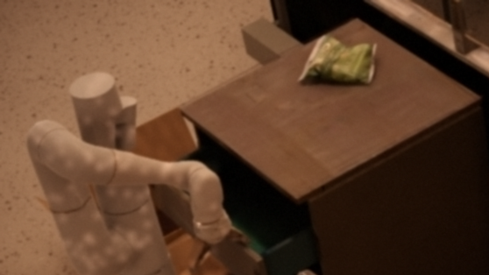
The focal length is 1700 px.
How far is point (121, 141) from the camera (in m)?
4.404
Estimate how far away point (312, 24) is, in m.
5.788
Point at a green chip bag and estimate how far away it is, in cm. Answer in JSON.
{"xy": [321, 64], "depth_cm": 480.5}
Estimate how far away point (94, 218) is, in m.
4.357
